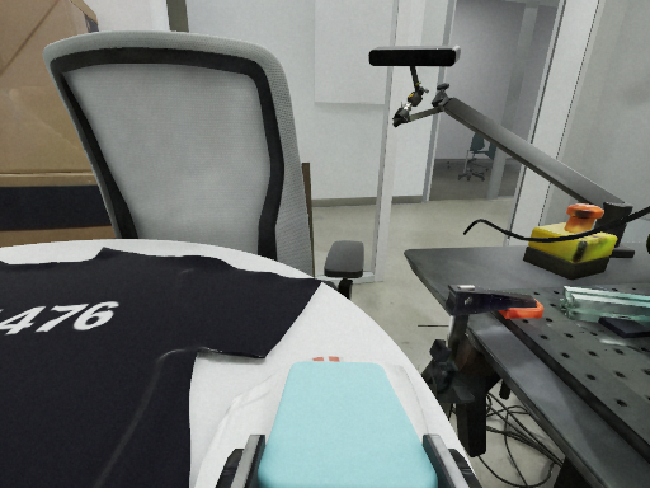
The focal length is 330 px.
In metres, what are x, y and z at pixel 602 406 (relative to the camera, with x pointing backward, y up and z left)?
(-0.238, -0.115, -0.197)

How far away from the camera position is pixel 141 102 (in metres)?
0.535

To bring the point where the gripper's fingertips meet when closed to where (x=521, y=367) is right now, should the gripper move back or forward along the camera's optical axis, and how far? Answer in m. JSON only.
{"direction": "forward", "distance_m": 0.129}

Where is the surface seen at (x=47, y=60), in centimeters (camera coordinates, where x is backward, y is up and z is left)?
(-53.8, 29.5, 44.6)

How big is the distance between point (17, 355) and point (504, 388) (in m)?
0.498

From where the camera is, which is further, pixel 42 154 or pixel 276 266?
pixel 42 154

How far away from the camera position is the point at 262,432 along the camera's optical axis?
23.4cm

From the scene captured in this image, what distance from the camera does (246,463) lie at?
127 millimetres

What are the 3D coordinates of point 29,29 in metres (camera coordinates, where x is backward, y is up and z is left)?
(-1.013, 0.648, 0.894)

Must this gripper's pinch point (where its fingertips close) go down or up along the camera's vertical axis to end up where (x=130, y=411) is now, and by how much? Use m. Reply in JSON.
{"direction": "down", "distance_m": 0.042}

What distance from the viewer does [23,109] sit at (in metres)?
1.071

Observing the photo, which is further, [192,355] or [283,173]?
[283,173]

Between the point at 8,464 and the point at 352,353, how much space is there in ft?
0.902

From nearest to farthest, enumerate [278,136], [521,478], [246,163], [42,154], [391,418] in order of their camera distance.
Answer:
1. [391,418]
2. [278,136]
3. [246,163]
4. [521,478]
5. [42,154]

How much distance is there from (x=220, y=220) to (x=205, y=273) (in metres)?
0.169

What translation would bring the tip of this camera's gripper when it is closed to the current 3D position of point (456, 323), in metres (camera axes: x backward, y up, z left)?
(-0.179, 0.013, -0.123)

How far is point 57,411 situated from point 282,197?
1.370 ft

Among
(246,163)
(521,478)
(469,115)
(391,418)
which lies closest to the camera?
(391,418)

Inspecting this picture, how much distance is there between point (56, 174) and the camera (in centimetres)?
113.1

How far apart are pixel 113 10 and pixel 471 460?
205.7 cm

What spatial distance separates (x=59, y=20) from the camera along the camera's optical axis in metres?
1.028

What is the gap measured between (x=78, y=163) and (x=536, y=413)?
1.431 meters

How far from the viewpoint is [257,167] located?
58.2 cm

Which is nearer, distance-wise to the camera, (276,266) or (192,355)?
(192,355)

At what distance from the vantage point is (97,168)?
0.647m

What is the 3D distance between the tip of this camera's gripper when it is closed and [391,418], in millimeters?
29

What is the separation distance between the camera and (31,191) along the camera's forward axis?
3.687 ft
